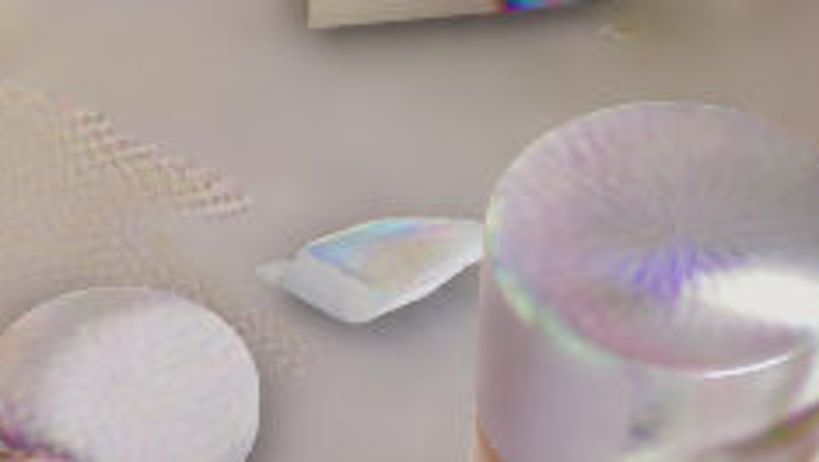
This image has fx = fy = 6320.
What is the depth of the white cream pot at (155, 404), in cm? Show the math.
Physical size ≈ 5.8 cm
Edges: (11, 327), (244, 460)
Apparent size = √((244 - 11)² + (460 - 327)²) = 268 px
Depth = focal length × physical size / apparent size = 6320 × 5.8 / 268 = 136.8 cm
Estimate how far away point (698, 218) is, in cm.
108.2
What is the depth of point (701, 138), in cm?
109.5
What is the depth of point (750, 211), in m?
1.083
